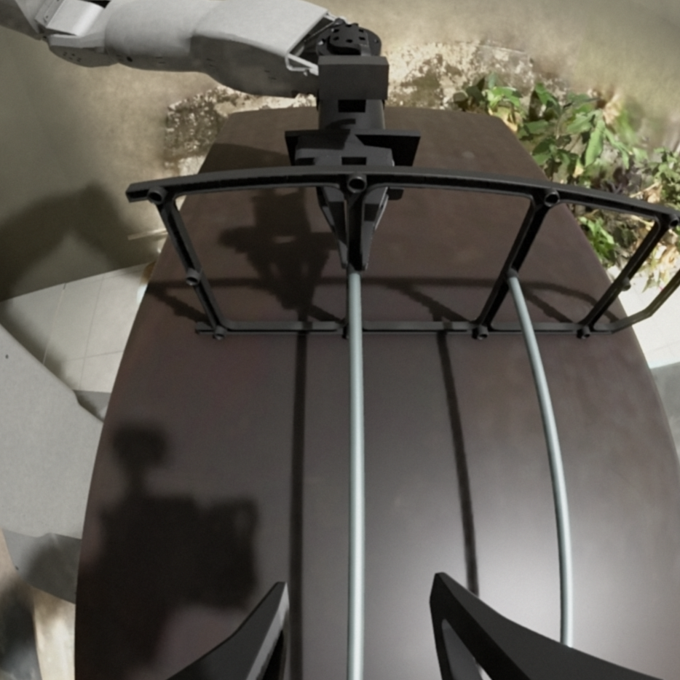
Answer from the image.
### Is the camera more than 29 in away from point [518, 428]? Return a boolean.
false

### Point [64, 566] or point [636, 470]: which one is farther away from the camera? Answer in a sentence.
Point [64, 566] is the more distant one.

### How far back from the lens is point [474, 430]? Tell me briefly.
Around 11.8 in.

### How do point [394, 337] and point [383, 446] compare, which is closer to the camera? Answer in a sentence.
Point [383, 446] sits closer.

